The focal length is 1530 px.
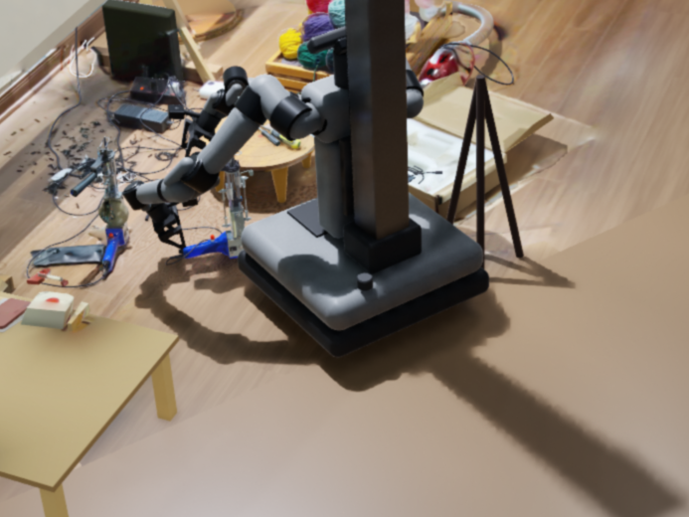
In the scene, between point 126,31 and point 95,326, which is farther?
point 126,31

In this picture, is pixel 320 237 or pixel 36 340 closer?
pixel 36 340

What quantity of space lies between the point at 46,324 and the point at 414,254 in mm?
929

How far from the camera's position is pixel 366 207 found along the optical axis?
3.77 metres

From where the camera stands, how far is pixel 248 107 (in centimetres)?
370.1

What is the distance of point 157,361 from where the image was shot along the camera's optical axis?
352.8 centimetres

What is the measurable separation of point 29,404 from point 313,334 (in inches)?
29.96

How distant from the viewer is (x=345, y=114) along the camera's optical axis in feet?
12.21

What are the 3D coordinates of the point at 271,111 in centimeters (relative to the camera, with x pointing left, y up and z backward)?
(17.5, 35.3, -368.2)

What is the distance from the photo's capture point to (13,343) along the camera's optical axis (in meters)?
3.60

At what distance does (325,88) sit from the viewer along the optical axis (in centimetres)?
371.1

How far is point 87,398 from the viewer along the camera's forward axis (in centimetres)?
342.7

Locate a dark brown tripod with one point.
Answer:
(479, 107)

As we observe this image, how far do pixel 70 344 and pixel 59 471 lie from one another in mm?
438

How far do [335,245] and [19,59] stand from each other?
1121 mm

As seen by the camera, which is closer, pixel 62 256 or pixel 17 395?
pixel 17 395

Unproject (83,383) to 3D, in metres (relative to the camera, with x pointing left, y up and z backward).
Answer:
(0.595, -0.284, -3.471)

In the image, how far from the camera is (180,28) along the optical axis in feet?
16.34
